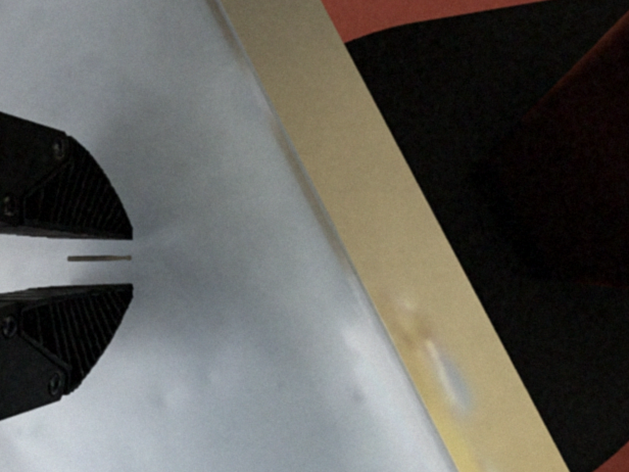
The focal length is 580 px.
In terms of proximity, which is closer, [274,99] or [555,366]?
[274,99]

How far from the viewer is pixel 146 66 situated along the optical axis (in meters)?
0.20

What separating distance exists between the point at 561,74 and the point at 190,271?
1.933 ft

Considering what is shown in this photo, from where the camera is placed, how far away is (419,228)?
15.0 cm

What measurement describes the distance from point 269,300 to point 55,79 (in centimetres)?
10.7

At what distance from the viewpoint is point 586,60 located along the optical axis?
0.29m

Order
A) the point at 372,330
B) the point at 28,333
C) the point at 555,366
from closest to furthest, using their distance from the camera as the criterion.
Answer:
the point at 28,333 < the point at 372,330 < the point at 555,366

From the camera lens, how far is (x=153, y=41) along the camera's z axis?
0.646 feet

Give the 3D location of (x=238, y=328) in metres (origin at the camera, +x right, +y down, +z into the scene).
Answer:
(-0.025, 0.030, 0.190)

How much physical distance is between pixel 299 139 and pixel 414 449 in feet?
0.34

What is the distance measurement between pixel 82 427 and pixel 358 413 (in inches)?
3.67

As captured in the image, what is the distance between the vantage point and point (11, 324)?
0.13 metres

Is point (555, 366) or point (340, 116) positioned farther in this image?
point (555, 366)

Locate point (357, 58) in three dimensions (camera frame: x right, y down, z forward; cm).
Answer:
(5.1, -20.8, 67.6)

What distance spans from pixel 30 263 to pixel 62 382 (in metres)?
0.07

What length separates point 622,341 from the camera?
24.81 inches

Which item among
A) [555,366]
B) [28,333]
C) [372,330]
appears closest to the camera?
[28,333]

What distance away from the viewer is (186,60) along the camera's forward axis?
0.20 meters

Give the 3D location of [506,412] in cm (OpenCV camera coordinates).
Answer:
(4.9, 4.4, 14.6)

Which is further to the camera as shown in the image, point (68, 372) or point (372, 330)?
point (372, 330)

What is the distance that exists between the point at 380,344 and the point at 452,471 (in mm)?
44

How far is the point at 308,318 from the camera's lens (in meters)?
0.19

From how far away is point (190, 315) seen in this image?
0.629 ft
